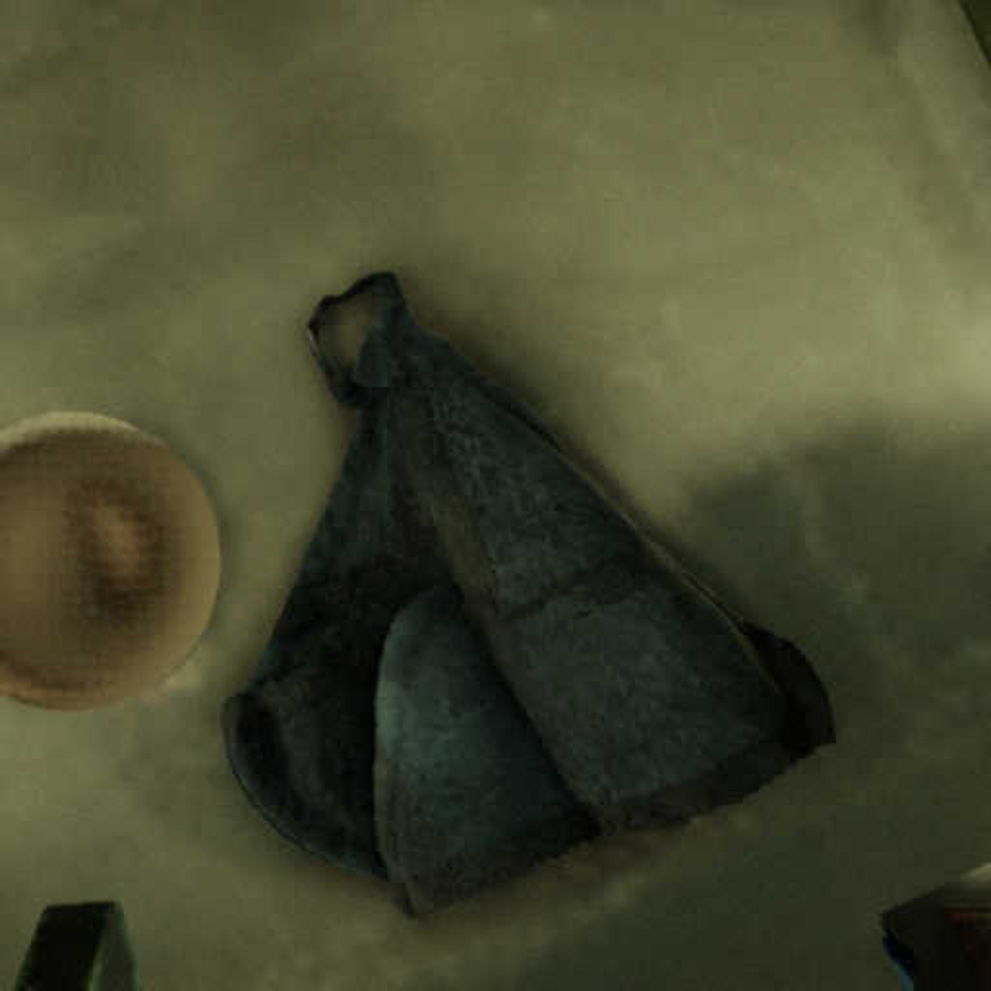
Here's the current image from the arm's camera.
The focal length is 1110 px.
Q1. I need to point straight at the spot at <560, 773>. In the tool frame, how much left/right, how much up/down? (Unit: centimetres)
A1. Right by 1.8 cm, then down by 15.8 cm.

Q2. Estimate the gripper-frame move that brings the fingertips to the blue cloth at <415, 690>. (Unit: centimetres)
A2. Left by 3.1 cm, then down by 13.9 cm, then forward by 20.2 cm.

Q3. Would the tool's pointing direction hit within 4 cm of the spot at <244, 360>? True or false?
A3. False.

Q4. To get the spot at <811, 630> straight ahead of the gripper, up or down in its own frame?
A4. Down.

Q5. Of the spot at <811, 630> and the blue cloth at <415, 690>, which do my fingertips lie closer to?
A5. The blue cloth.

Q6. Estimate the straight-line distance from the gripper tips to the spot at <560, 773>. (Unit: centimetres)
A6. Approximately 24.2 cm.

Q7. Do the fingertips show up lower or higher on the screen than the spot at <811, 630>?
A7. Lower.

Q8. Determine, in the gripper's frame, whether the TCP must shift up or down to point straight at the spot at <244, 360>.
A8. Down.

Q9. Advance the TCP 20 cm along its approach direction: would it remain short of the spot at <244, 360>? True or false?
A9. True.

